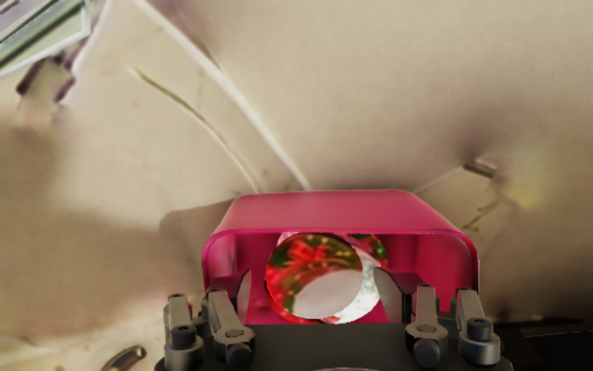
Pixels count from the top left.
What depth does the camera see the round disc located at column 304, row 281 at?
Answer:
24.2 centimeters
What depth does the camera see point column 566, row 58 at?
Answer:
23.9 centimeters
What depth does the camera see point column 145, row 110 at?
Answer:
24.3 centimeters
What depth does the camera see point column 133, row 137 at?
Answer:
24.8 centimeters
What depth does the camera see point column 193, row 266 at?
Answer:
27.3 centimeters
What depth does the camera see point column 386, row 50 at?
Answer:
23.6 centimeters
